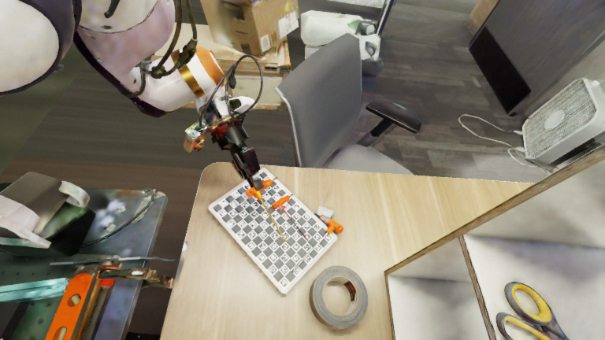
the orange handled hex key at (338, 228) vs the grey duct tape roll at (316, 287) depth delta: 0.097 metres.
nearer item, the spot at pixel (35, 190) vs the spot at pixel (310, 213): The spot at pixel (35, 190).
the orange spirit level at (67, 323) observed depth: 0.419 metres.
